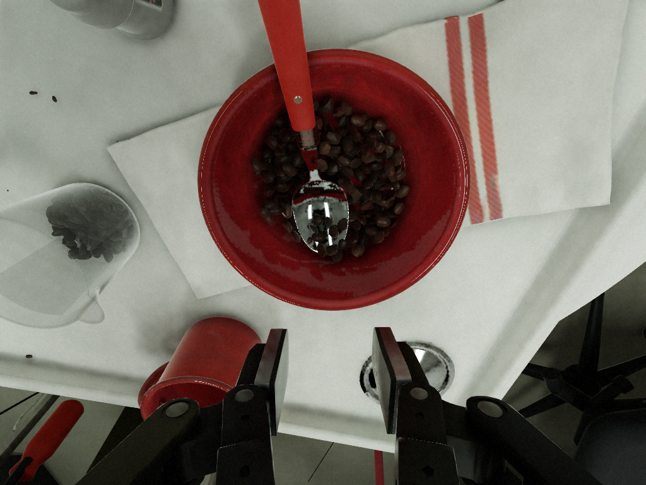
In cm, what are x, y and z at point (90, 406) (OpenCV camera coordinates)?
(-101.4, 71.4, 149.2)

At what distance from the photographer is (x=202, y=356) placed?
27.6cm

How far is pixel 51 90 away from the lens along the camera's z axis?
237 millimetres

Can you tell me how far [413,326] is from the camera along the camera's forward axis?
32.9cm

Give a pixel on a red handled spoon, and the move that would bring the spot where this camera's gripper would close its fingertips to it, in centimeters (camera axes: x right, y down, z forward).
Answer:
[286, 52], offset (-2.0, -13.1, 1.1)

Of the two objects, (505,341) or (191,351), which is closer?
(191,351)

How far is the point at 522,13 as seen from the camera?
0.679 ft

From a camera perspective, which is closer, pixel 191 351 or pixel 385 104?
pixel 385 104

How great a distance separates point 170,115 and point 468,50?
0.674 ft

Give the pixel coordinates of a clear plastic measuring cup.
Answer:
[79,258]

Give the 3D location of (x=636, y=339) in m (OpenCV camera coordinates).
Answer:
(1.177, 0.363, 1.282)

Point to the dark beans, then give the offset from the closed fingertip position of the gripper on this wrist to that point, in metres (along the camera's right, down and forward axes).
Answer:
(287, 161), offset (-0.028, -0.099, 0.091)

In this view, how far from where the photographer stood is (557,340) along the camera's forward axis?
1289mm

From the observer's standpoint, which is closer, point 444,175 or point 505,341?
point 444,175

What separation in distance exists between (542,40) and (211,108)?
0.717 ft

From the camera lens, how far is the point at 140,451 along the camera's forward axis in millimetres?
83

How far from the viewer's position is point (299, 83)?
0.170 metres

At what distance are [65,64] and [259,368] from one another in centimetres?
24.9

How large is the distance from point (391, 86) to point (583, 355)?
1.333 m

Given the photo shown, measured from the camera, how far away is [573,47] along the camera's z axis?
20.9 centimetres
